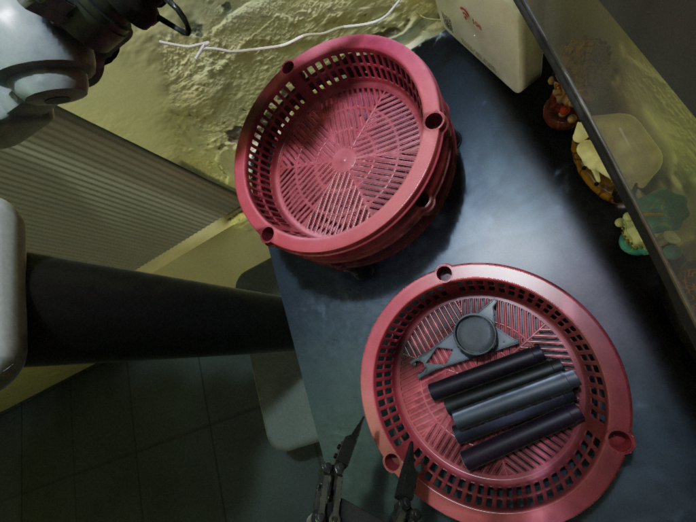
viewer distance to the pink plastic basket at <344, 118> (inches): 21.9
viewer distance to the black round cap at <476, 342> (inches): 19.4
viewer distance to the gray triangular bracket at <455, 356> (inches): 20.2
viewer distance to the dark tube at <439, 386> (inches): 19.7
